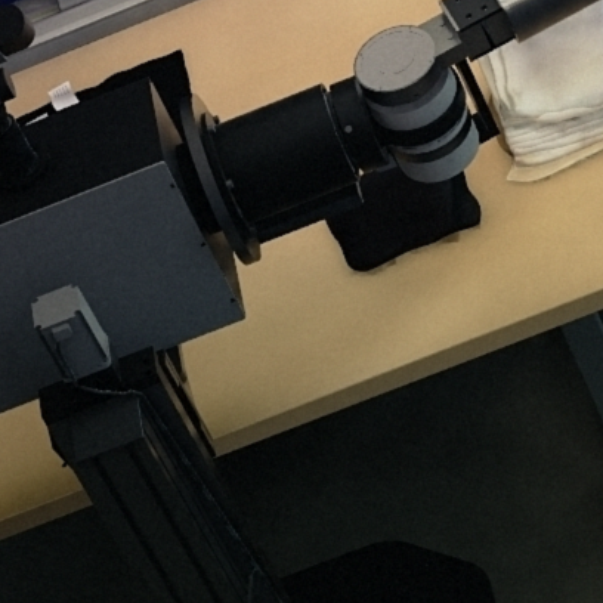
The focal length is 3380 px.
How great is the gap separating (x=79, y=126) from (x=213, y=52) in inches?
35.10

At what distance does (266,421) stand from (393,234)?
0.996 feet

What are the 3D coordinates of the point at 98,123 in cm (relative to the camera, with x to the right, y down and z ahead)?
(-22.9, -20.1, 380.6)

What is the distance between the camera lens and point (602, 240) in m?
4.12

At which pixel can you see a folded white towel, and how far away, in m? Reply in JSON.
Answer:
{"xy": [541, 155], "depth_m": 4.242}

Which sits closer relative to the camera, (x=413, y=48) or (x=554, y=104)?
(x=413, y=48)

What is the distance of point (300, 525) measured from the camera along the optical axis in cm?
504.7

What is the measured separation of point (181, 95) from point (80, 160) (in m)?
0.88

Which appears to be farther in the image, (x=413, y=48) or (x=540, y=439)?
(x=540, y=439)

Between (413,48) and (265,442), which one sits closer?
(413,48)

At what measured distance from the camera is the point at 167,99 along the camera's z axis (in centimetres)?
464.0

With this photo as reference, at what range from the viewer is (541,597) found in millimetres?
4767

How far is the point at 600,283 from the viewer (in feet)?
13.33

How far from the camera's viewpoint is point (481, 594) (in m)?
4.37

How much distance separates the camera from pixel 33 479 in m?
4.19

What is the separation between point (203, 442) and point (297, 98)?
0.41m

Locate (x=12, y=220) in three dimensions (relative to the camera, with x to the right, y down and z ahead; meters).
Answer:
(-0.320, -0.089, 3.735)

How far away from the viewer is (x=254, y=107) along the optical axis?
4562mm
